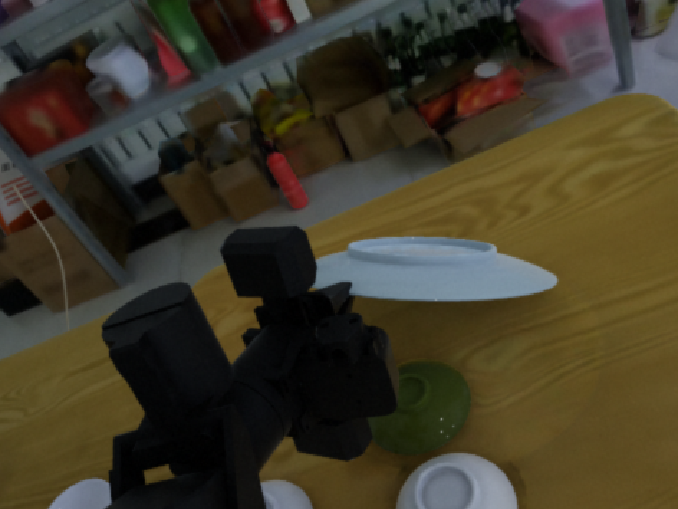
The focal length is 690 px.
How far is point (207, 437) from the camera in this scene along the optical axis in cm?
36.0

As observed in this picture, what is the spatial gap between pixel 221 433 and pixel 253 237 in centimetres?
13.8

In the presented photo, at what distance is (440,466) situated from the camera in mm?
548

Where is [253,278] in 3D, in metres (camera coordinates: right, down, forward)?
(-0.057, 0.016, 0.455)

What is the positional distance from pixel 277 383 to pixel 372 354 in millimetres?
61

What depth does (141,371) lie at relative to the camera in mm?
356

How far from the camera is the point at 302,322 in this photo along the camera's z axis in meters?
0.475

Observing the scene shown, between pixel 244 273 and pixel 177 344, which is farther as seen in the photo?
pixel 244 273

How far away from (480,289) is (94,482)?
0.429 metres

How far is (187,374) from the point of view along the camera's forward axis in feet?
1.222

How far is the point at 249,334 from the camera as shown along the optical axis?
48.4 centimetres

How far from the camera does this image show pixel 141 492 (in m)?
0.352

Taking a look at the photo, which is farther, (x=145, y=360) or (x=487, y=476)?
(x=487, y=476)

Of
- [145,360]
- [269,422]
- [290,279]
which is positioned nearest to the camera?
[145,360]

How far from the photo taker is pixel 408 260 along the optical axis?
1.881 ft

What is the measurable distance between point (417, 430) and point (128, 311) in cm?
30.2

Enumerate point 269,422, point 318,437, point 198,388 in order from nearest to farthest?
point 198,388 < point 269,422 < point 318,437

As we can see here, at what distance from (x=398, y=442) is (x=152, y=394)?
295 millimetres

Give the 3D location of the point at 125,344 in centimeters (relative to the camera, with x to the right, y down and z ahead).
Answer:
(-11.2, 4.7, 35.3)

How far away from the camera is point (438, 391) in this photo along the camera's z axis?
2.010 ft

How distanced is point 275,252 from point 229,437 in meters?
0.127

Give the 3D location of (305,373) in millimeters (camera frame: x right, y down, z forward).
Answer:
(-22, 75, 436)

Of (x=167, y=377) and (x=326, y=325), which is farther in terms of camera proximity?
(x=326, y=325)
